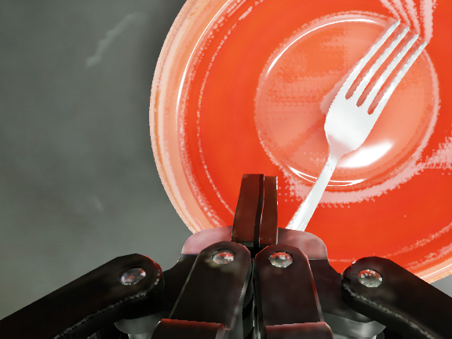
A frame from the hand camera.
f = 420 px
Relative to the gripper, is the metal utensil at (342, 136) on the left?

no

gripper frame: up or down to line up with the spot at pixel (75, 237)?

down

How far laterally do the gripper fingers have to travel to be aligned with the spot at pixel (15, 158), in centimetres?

left by 14.2 cm

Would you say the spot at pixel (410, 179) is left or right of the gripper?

right

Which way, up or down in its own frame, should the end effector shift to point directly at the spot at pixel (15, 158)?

down

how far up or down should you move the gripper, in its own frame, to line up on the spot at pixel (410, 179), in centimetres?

down by 3.9 cm

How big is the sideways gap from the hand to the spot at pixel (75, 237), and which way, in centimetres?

left by 12.1 cm

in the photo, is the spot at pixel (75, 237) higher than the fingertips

no

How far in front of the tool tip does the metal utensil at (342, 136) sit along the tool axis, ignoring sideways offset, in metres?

about 0.077 m

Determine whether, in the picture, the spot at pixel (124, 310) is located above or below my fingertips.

below

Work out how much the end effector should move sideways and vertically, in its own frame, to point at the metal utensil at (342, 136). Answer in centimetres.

right by 3.7 cm and down by 1.1 cm

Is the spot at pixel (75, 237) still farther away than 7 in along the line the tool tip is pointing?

no

